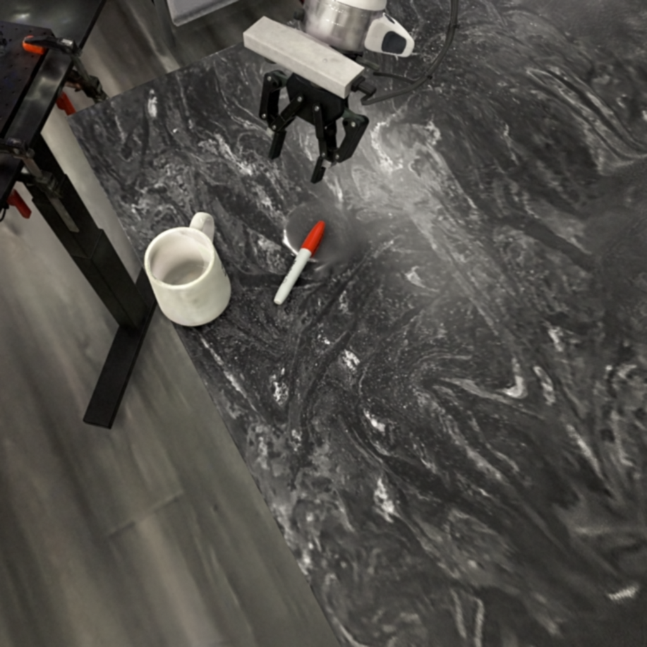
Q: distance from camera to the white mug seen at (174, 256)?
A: I'd say 984 millimetres.
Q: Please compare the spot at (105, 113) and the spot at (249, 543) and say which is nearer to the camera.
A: That would be the spot at (105, 113).
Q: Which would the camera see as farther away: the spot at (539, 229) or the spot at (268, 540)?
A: I'd go with the spot at (268, 540).
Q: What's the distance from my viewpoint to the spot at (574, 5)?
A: It's 1216 millimetres away.
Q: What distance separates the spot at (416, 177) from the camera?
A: The camera is 1078 millimetres from the spot at (416, 177).
